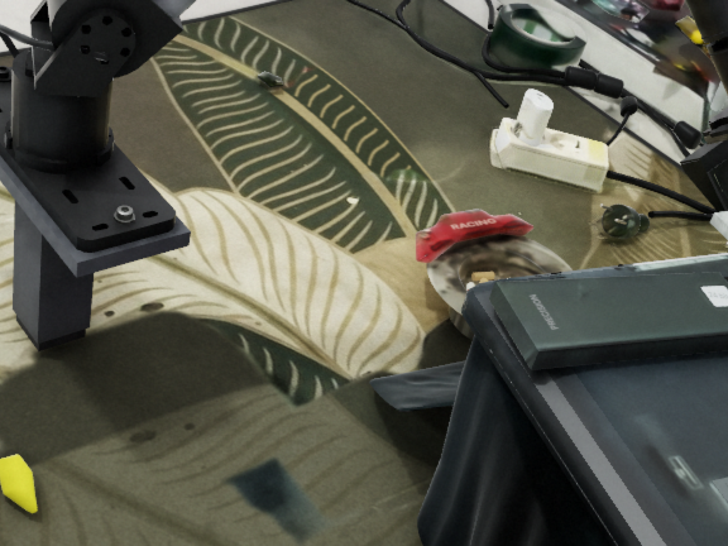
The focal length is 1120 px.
For this image, determine the depth of the white charger at (x=533, y=111). (Unit: inches) Leave out the unit.
45.3
What's the length of the vector from the white power strip at (x=568, y=167) to the spot at (x=41, y=194) in inches? Leave out the unit.
24.4
How far are the dark grey screwdriver case at (x=570, y=331) and the white charger at (x=533, y=111) from each other in inches? Leave out the unit.
22.5
The black power plug at (x=622, y=221) closer than the dark grey screwdriver case at (x=570, y=331)?
No
